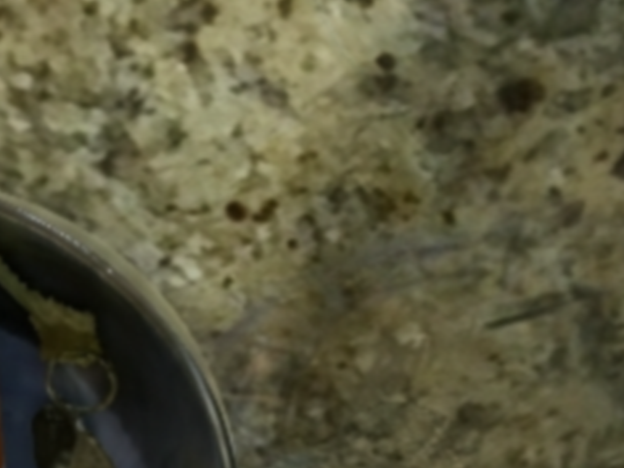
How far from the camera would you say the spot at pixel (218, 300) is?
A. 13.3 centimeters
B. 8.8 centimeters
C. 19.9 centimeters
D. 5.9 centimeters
C
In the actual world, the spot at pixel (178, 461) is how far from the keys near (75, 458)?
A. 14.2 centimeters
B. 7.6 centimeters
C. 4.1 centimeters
C
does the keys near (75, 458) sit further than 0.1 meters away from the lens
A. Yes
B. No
A
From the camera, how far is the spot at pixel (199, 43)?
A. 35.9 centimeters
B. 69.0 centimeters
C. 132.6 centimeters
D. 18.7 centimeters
D
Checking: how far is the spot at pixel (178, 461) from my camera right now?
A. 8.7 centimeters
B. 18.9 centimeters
B
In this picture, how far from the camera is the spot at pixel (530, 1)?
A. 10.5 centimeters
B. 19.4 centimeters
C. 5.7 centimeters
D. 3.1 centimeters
B
